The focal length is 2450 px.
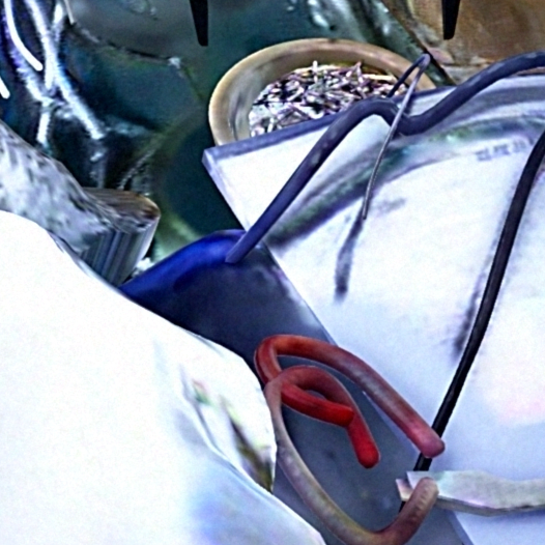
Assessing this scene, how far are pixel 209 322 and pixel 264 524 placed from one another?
133 millimetres

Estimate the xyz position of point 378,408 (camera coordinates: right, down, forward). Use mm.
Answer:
(36, 46, 827)

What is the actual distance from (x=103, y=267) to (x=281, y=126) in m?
0.114

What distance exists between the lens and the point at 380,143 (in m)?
0.900

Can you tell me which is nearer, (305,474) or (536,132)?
(305,474)

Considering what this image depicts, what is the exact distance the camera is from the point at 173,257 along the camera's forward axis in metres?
0.868

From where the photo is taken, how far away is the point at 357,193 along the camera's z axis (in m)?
0.885

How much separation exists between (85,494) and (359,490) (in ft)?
0.403

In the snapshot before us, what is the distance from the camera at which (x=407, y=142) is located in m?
0.901

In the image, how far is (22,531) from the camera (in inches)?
27.51

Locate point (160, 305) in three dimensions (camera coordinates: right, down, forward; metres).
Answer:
(-0.039, 0.011, 0.848)

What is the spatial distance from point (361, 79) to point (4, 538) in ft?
1.205

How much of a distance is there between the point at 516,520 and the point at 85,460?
0.154 metres

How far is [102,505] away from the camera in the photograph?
2.315ft

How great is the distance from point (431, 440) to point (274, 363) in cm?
5.9

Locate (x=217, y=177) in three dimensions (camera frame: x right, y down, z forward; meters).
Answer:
(-0.020, -0.035, 0.892)

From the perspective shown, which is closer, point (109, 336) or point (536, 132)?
point (109, 336)

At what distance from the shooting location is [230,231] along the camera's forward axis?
34.70 inches

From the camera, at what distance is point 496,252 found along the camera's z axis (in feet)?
2.808

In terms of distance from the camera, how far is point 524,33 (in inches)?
41.46
